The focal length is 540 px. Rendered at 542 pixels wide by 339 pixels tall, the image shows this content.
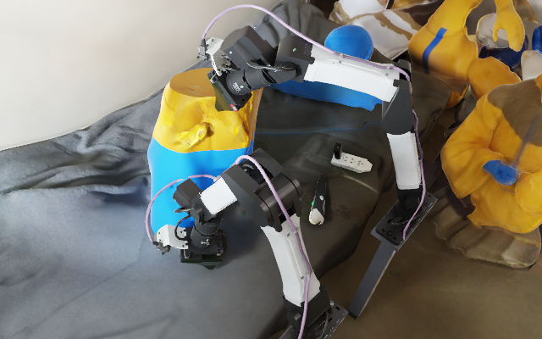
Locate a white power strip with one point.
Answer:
(352,165)

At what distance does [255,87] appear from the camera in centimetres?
111.5

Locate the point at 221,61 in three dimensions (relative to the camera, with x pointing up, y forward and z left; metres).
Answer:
(0.228, 1.137, 0.104)

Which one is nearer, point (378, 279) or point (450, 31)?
point (378, 279)

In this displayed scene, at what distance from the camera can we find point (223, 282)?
1.38m

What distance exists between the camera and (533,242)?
76.15 inches

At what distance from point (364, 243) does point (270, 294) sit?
2.523ft

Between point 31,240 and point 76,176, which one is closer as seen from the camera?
point 31,240

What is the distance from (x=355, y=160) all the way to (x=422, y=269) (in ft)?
2.04

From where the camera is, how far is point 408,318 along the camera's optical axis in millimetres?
1886

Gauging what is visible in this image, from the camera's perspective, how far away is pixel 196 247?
127.8cm

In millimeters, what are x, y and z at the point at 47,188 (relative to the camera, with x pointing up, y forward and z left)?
(-48, 1368, 568)

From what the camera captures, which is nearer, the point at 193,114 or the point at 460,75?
the point at 193,114

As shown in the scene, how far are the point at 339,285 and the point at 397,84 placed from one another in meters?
1.07

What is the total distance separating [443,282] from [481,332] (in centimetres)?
21.0

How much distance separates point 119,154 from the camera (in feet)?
4.94

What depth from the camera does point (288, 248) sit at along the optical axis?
3.244ft

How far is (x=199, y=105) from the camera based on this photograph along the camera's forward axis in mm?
1234
